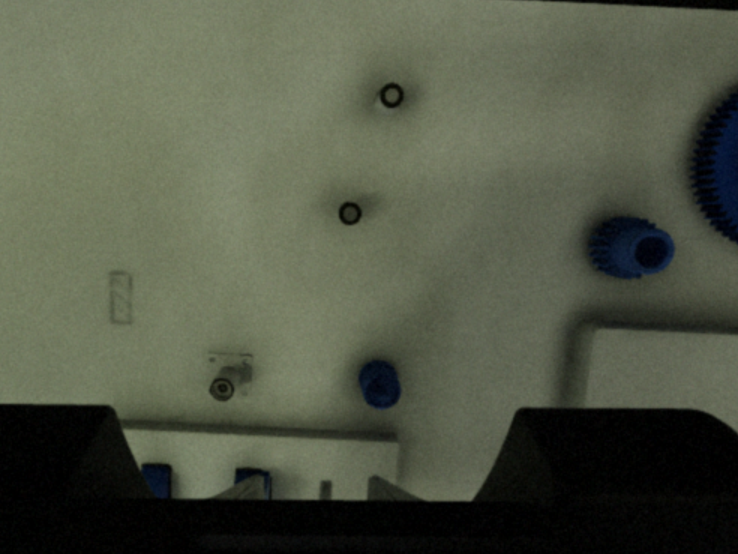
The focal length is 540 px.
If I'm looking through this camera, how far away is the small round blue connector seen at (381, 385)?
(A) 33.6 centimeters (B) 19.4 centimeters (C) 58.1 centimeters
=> (B)
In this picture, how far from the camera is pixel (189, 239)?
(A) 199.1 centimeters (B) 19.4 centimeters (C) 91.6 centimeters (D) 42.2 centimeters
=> (B)
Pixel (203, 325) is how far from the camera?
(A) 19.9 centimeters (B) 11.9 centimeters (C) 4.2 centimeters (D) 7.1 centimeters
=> (A)
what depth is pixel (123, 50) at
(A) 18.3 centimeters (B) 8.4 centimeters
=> (A)
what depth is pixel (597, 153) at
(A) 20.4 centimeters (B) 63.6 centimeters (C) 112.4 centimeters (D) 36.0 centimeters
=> (A)
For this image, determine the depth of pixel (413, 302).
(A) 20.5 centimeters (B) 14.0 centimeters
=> (A)
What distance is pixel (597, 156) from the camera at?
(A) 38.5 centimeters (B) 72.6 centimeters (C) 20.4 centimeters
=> (C)
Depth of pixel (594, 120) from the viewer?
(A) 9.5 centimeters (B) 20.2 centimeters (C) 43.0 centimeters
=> (B)
